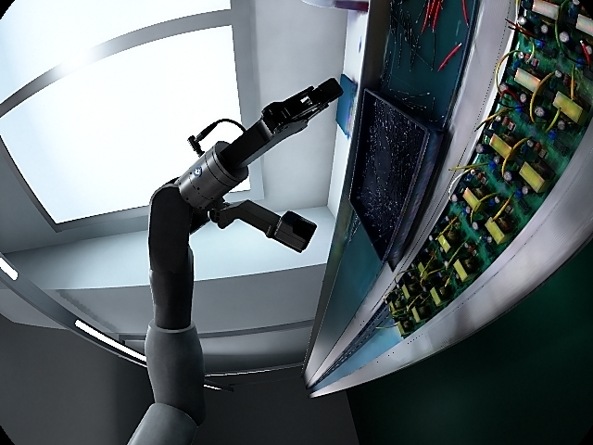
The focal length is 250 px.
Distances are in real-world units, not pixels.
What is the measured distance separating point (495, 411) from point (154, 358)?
157.4 centimetres

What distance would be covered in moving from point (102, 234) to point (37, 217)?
0.414 metres

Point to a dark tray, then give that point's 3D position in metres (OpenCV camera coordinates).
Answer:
(431,140), at (0.148, -0.090, 0.234)

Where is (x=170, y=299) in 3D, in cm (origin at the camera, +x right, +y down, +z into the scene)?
(-17.0, 10.5, 29.5)

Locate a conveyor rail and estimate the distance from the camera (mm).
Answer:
[492,292], 195 mm

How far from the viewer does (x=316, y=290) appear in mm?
908

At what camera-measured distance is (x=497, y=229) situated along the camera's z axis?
17.6 cm

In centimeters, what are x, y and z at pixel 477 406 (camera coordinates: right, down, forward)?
(105.3, 106.9, 87.5)

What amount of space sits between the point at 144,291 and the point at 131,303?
0.146m

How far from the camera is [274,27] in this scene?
528 mm

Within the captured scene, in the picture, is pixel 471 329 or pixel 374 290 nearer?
pixel 471 329

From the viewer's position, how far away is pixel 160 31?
17.78 inches

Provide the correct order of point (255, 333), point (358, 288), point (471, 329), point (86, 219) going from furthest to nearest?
point (255, 333) → point (86, 219) → point (358, 288) → point (471, 329)

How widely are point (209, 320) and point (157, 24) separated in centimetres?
109.1

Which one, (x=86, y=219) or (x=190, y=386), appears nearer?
(x=190, y=386)

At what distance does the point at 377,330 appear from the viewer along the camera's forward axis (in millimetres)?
699

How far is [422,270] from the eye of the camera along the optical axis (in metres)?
0.307

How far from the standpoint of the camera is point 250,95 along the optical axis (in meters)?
0.664

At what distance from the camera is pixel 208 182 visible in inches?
10.48
